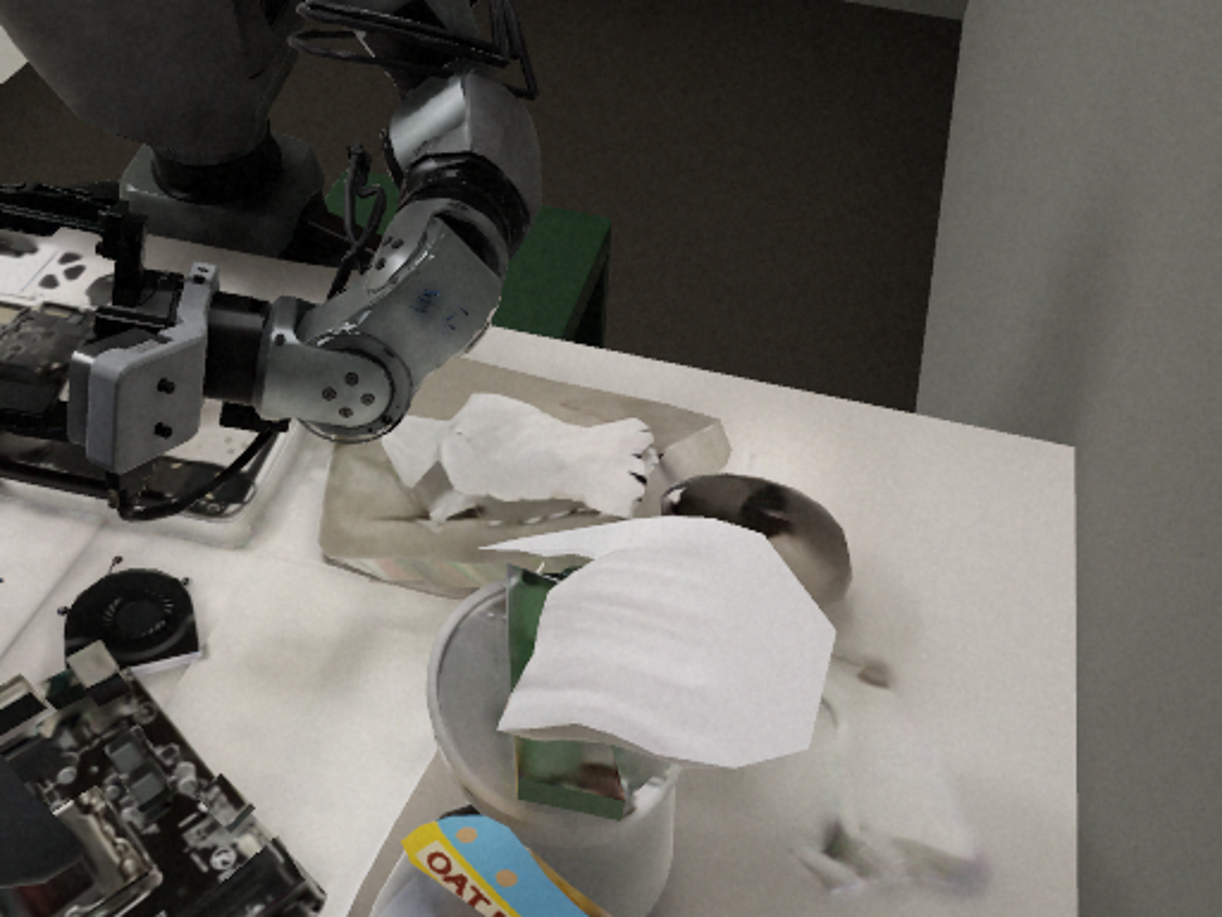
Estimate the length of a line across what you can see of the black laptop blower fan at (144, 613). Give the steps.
Real size ≈ 6.6 cm
Endpoints: (65, 624), (195, 607)
Size in the image = sqrt((195 - 65)^2 + (624 - 607)^2) = 131 px
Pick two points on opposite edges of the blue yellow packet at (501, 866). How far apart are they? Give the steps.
Real size ≈ 2.7 cm
Endpoints: (473, 907), (520, 842)
Size in the image = sqrt((520 - 473)^2 + (907 - 842)^2) = 80 px
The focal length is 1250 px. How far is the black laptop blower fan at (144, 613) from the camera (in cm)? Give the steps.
Depth = focal length * real size / size in the image = 1250 * 6.6 / 131 = 63.0 cm
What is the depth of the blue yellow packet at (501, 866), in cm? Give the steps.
Depth = focal length * real size / size in the image = 1250 * 2.7 / 80 = 42.2 cm
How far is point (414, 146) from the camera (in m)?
0.645
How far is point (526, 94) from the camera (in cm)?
66.1
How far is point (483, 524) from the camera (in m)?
0.691
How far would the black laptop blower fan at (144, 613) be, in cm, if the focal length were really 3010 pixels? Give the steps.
Depth = focal length * real size / size in the image = 3010 * 6.6 / 131 = 151.6 cm
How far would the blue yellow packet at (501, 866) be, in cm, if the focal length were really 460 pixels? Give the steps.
Depth = focal length * real size / size in the image = 460 * 2.7 / 80 = 15.5 cm
